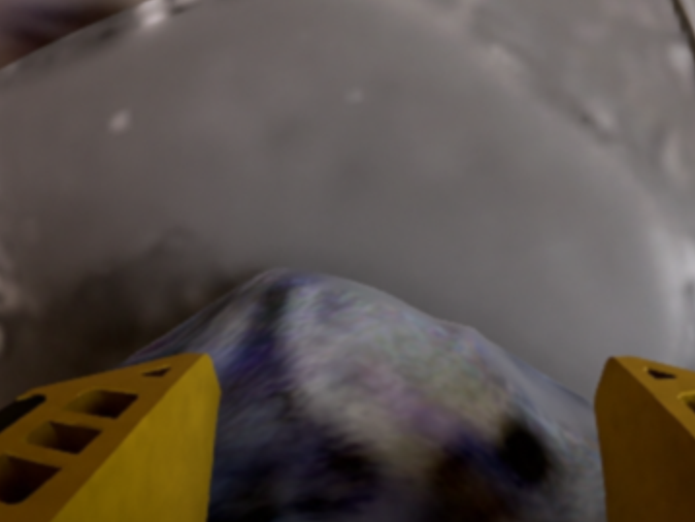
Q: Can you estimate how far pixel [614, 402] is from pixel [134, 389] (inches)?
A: Just about 3.4 inches.
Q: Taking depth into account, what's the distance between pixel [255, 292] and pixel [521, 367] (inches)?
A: Just about 2.9 inches.
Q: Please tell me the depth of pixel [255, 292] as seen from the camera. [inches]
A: 5.1 inches.
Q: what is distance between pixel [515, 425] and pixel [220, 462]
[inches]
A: Somewhere around 2.5 inches.
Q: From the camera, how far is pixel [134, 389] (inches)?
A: The camera is 3.1 inches from pixel [134, 389].
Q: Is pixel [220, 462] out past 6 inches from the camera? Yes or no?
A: no
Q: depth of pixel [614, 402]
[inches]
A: Looks like 3.4 inches.
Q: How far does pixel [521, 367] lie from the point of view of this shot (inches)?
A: Close to 5.2 inches.
